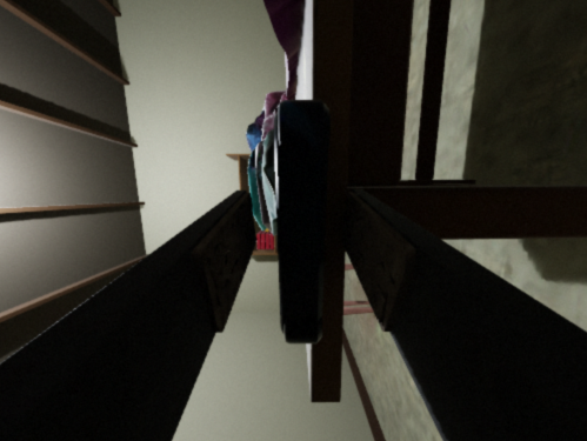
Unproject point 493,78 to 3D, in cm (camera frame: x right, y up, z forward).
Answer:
(80.7, 57.3, 75.5)

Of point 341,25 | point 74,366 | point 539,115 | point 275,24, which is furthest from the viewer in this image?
point 539,115

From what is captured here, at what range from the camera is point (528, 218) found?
0.552 feet

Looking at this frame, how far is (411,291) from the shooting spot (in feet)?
0.124

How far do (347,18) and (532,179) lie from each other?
95.3 centimetres

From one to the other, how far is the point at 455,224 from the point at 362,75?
0.158m

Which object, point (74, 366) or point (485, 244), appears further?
point (485, 244)

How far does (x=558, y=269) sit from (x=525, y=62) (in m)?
0.708

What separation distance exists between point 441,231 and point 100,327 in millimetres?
217

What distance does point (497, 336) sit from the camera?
22 mm

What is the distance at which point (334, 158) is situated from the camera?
0.331 ft

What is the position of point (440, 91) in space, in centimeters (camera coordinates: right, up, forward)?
(61.7, 54.3, 78.5)

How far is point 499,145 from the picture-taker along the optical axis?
732 millimetres

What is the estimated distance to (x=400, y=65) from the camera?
16.4 cm

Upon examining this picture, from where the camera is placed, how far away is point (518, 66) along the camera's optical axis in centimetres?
67.3

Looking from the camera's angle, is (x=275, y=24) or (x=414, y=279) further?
(x=275, y=24)

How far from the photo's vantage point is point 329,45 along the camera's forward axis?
0.307 feet
